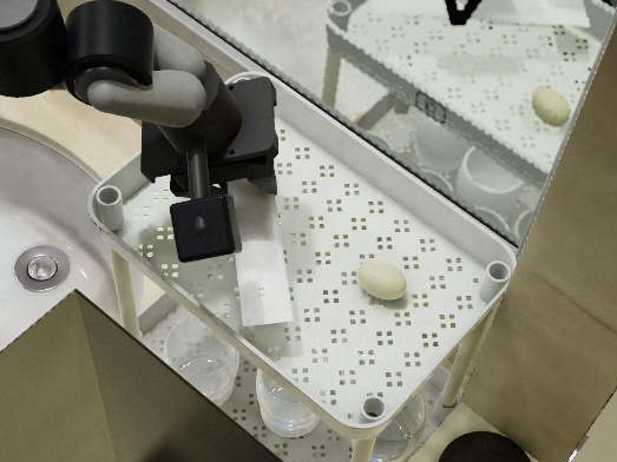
**Question:** How far back from the lens is the cream soap bar at pixel [378, 274]?
A) 55.0in
B) 34.1in
C) 21.1in
**Answer:** B

**Question:** The point at [6, 218] or the point at [480, 367]: which one is farther away from the camera?
A) the point at [480, 367]
B) the point at [6, 218]
**Answer:** B

**Question:** Looking at this photo, what's the depth of the point at [273, 345]?
A) 17.1in
B) 33.8in
C) 8.7in
**Answer:** B

**Question:** which one is more distant the point at [326, 460] or the point at [503, 319]
A) the point at [326, 460]
B) the point at [503, 319]
**Answer:** A

**Question:** Compute the depth of the point at [465, 44] in camera coordinates.
A) 55.2in
B) 32.5in
**Answer:** B

**Question:** Guess how far the point at [289, 124] is from the lens.
A) 8.4in
B) 38.4in
C) 17.9in
D) 3.9in
**Answer:** B

